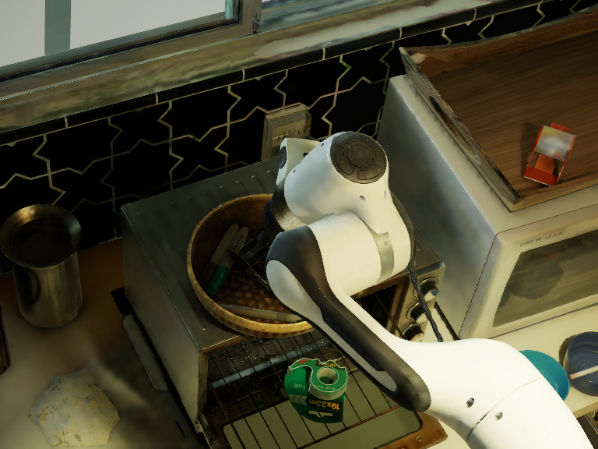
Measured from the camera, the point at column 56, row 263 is 1.69 m away.
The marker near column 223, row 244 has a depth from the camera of 1.61 m.
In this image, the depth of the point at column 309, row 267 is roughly 1.18 m.
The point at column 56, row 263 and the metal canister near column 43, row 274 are 0.03 m apart.
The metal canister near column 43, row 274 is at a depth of 1.71 m.
